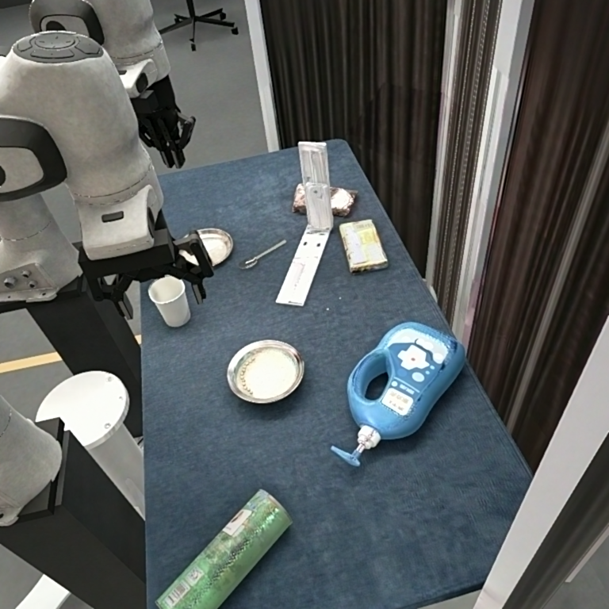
### Of the two, the bowl at (249, 353) and the green chips can at (248, 540), which one is farther back?
the bowl

### Please compute the straight-line distance between the white folding stand at (319, 203) and the blue pump bottle at (411, 349).
roughly 0.44 metres

### Okay, the white folding stand at (319, 203) versus the blue pump bottle at (411, 349): which one's closer to the camera?
the blue pump bottle

